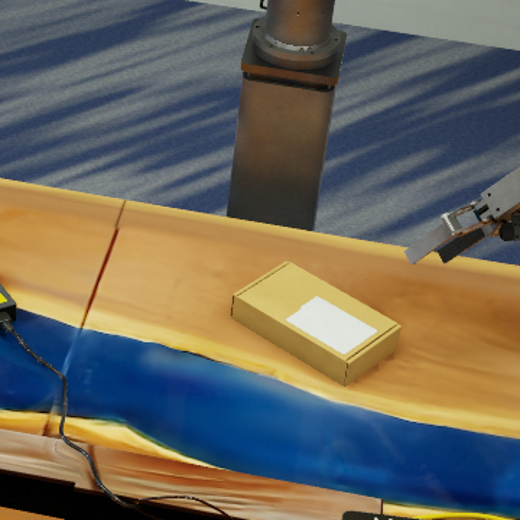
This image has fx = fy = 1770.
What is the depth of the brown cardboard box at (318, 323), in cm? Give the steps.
Real size ~ 21.6 cm
Edge pixels: (251, 283), (380, 360)
Size in the image = sqrt((380 - 251)**2 + (360 - 283)**2) = 150 px
Distance from the camera = focal length * real size / size in the image = 1770 * 21.6 / 150 = 254.9 cm
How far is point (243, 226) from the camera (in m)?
2.702
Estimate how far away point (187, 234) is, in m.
2.673
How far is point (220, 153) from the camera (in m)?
4.165
